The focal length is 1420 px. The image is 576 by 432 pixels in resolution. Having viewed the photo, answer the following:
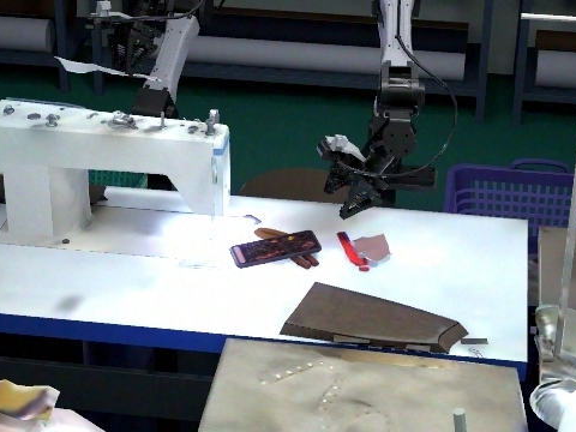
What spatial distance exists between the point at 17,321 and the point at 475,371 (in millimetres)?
794

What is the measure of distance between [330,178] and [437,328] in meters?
0.408

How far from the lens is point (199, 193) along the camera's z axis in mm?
2608

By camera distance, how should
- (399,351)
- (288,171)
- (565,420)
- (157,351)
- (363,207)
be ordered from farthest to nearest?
(288,171) > (157,351) > (363,207) > (399,351) > (565,420)

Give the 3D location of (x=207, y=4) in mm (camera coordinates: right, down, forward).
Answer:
(-171, -447, 2989)

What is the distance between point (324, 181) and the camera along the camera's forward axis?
139.50 inches

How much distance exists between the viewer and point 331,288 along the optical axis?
2502mm

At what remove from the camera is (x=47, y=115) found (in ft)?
8.665

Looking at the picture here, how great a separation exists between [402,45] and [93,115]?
58.9 cm

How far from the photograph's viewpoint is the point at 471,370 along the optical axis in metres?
2.326

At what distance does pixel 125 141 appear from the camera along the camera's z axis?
257.9cm

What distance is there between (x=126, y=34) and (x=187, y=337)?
64.7 centimetres

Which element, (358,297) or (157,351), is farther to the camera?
(157,351)

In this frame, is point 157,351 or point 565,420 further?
point 157,351

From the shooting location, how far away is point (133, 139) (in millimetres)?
2576

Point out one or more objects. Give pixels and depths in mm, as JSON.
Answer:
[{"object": "black phone", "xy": [253, 258], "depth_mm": 2610}, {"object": "purple plastic basket", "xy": [454, 198], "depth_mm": 3290}]

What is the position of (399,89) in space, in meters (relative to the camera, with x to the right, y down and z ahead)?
(0.199, -0.227, 2.540)

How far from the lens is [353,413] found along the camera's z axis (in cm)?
221.5
